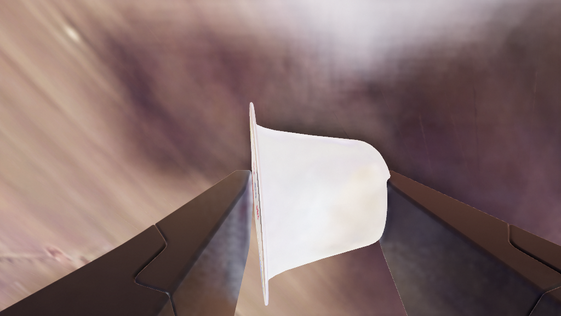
Can you tell how far the white jelly cup at x=317, y=208 is from the camera? Reply in plain English.
Relative to the camera, the white jelly cup at x=317, y=208 sits at a depth of 0.08 metres.
depth check: point x=187, y=164 vs point x=388, y=166, which is farther
Reply in plain English.
Measured from the camera, the farther of point x=187, y=164 and point x=388, y=166 is point x=187, y=164.
Depth estimate for point x=28, y=36, please. Reply in plain English.
The range from the camera to point x=28, y=36 is 0.11 metres.
What's the z-distance of point x=288, y=179 from the camera? Reply in plain English.
Point x=288, y=179 appears at a camera distance of 0.07 metres.
Roughly how far is the white jelly cup at x=317, y=208 from point x=557, y=197 in the actual scene? Reply in plain English.
The white jelly cup at x=317, y=208 and point x=557, y=197 are 0.07 metres apart.
Which has more distance from the camera: point x=557, y=197 or point x=297, y=236? Reply in plain English.
Between point x=297, y=236 and point x=557, y=197, the more distant from the lens is point x=557, y=197.
From where this photo was taken, how far away is point x=344, y=3? Reply in plain English.
In camera coordinates, point x=344, y=3 has a depth of 0.08 metres.
